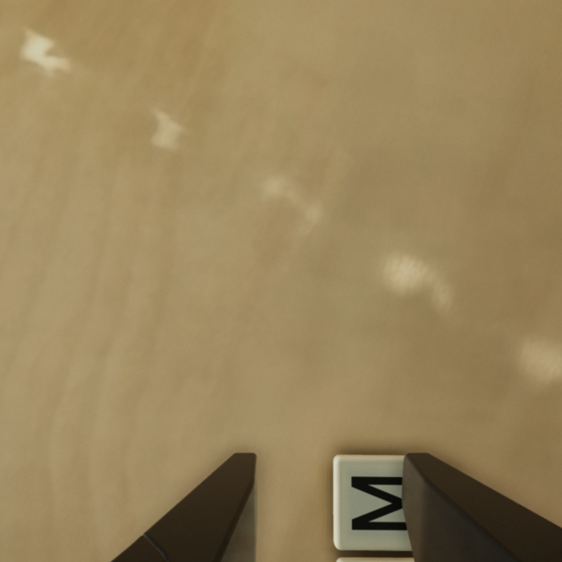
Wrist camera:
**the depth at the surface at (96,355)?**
13.2 centimeters.

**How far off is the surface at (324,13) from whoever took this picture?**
14.5 centimeters.

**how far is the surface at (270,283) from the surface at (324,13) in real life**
6.7 centimeters.

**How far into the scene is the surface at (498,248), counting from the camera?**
13.7 centimeters.

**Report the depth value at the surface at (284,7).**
14.5 centimeters.

